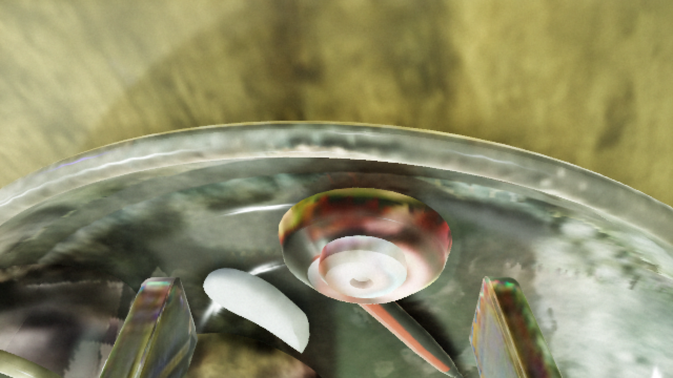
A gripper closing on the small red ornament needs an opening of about 45 millimetres.
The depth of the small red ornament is 109 millimetres.
